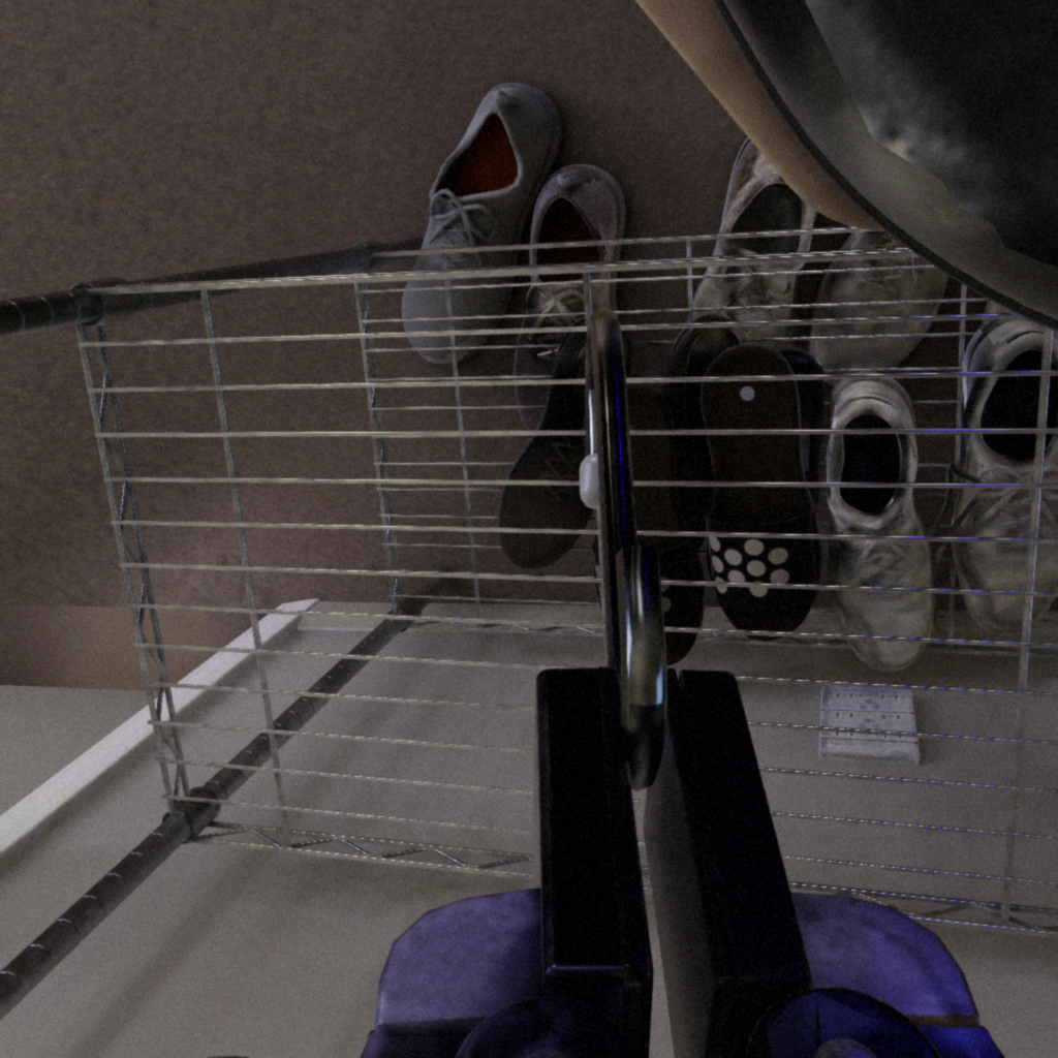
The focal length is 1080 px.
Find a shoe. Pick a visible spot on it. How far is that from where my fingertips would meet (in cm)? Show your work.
Where the fingertips would meet: pixel (625, 755), depth: about 10.9 cm
Shoe: pixel (462, 201), depth: about 108.7 cm
Ahead = object depth - fingertip depth = 108.7 - 10.9 = 97.8 cm
Right of the fingertips: about -7.7 cm
Down from the fingertips: about -35.4 cm
Total distance = sqrt(ahead^2 + right^2 + down^2) = sqrt(97.8^2 + (-7.7)^2 + (-35.4)^2) = 104.3 cm
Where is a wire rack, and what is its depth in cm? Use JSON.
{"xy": [37, 956], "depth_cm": 65.2}
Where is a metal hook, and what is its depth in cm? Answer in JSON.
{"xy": [611, 471], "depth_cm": 11.7}
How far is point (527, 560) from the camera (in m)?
1.09
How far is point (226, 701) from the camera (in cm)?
115.6
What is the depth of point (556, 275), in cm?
115.7
